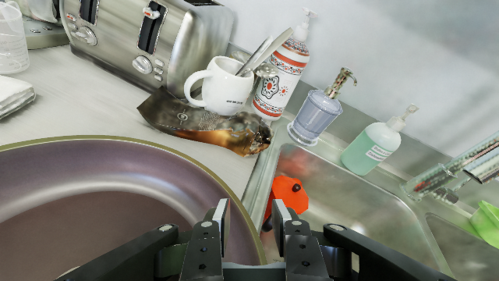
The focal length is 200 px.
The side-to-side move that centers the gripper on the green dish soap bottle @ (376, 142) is 284 mm right.
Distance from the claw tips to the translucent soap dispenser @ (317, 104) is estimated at 345 mm.
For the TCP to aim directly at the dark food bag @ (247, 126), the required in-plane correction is 5 mm left and 68 mm up.
